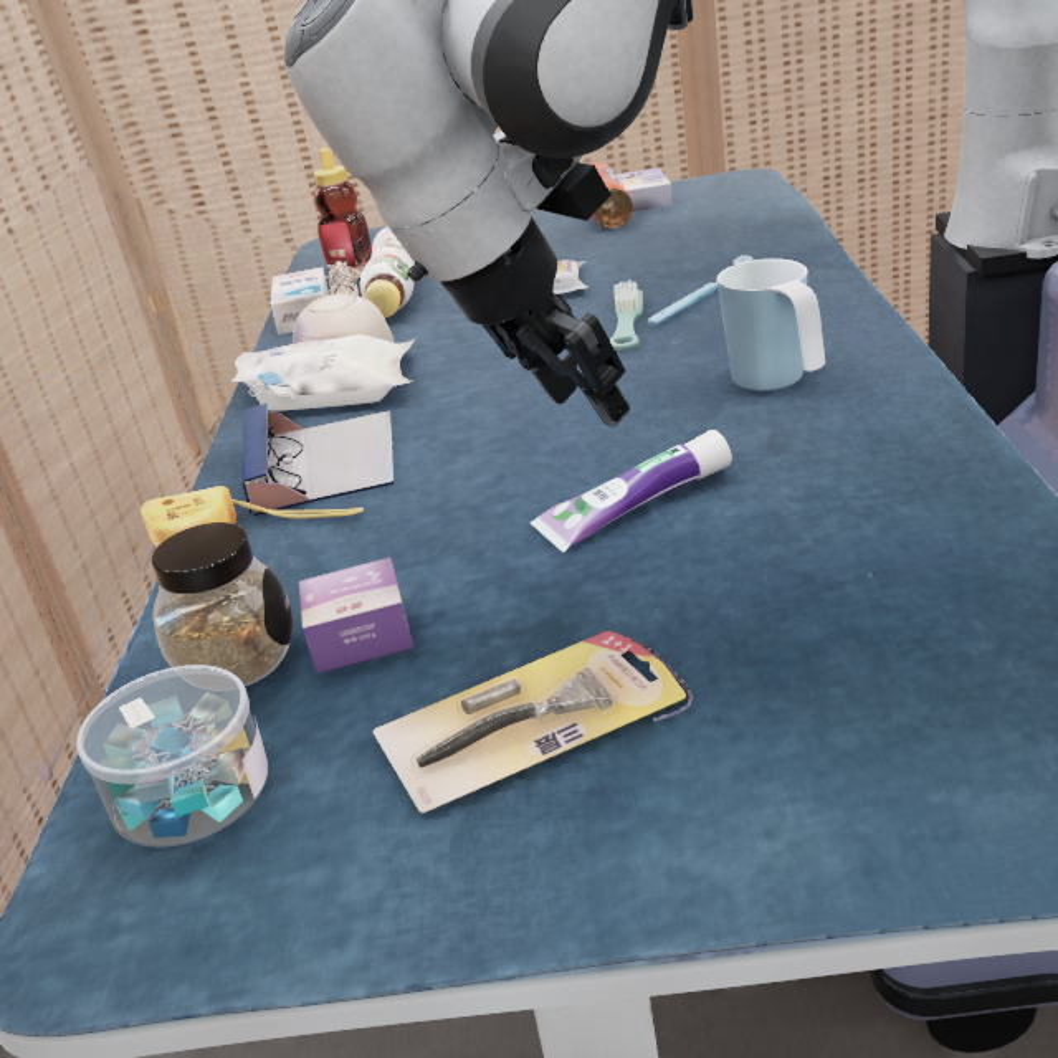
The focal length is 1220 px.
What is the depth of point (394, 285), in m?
1.412
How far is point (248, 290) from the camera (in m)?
2.123
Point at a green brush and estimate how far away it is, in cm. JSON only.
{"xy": [624, 291], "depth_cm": 134.8}
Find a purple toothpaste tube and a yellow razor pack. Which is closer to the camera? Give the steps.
Purple toothpaste tube: pixel (576, 511), depth ≈ 94.6 cm
Yellow razor pack: pixel (609, 695), depth ≈ 74.7 cm
Depths: 74.7 < 94.6
Closer: yellow razor pack
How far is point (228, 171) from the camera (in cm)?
201.7
